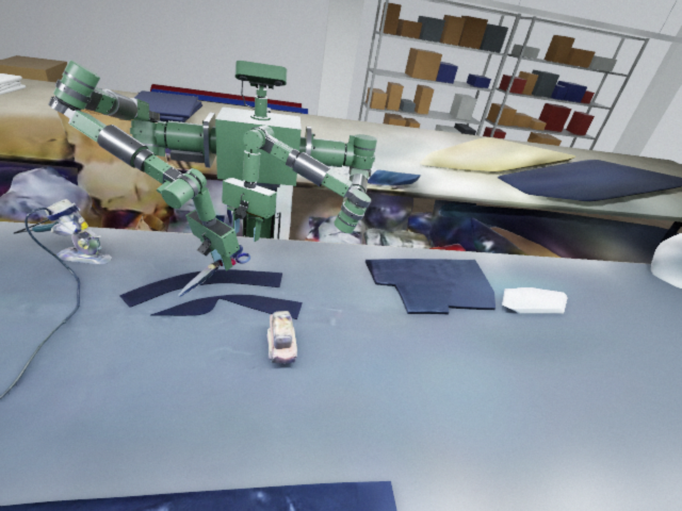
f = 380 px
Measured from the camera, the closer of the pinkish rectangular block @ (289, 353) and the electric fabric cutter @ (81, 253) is the pinkish rectangular block.
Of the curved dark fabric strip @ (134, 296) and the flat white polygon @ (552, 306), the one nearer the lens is the curved dark fabric strip.
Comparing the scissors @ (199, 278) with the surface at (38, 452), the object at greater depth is the scissors @ (199, 278).
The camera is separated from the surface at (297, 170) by 104.5 cm.
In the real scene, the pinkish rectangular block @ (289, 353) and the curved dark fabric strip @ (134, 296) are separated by 51.6 cm, point to point.
